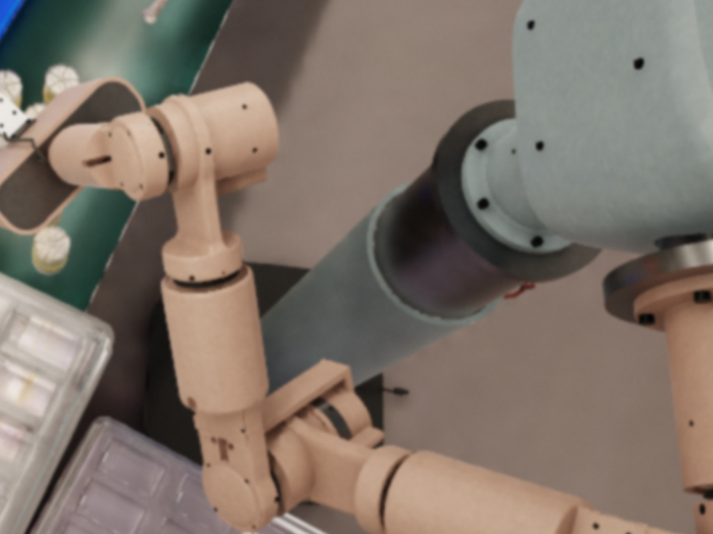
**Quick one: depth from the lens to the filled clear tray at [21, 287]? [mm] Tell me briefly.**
Close to 1027 millimeters.

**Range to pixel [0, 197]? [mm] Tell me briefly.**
About 749 millimeters.

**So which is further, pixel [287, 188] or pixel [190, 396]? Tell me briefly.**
Farther: pixel [287, 188]

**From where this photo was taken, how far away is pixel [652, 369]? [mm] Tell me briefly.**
It's about 2212 millimeters away.

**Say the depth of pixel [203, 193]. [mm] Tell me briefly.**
The camera is 668 millimeters from pixel [203, 193].

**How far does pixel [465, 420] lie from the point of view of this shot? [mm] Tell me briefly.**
Looks like 2040 millimeters.

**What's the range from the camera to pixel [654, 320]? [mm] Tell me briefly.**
731 millimeters.

